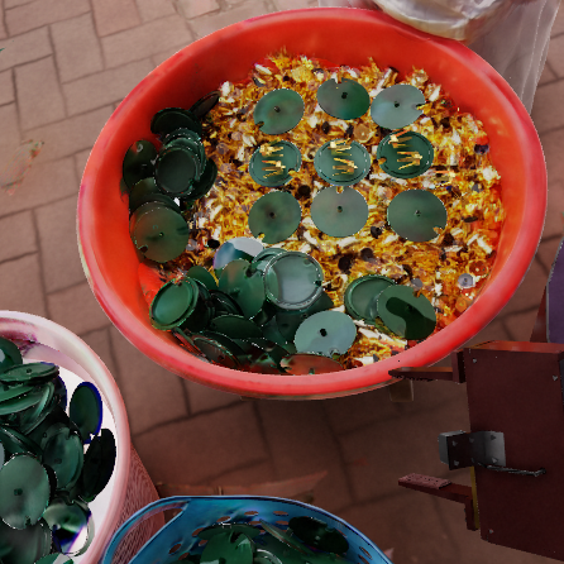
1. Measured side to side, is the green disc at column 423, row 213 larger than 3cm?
Yes
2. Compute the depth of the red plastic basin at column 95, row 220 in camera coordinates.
109.5cm
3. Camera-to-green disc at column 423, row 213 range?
106.6cm
